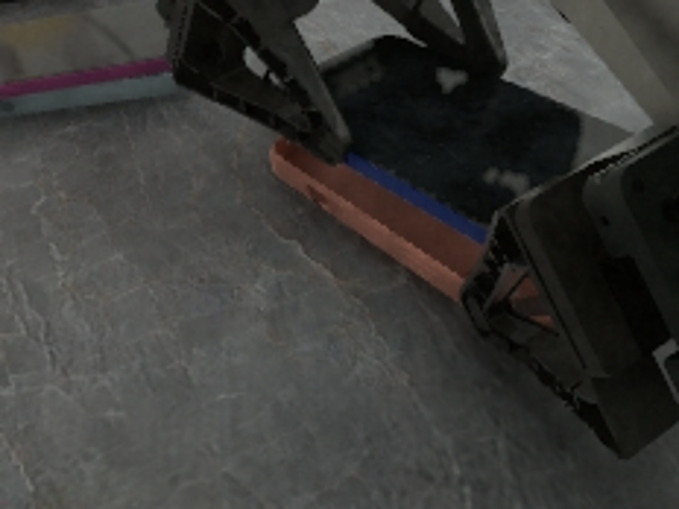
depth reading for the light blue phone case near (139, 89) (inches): 18
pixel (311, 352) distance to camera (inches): 13
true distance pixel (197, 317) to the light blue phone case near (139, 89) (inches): 6
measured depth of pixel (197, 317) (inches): 13
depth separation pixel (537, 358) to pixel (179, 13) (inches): 3
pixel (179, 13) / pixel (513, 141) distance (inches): 5
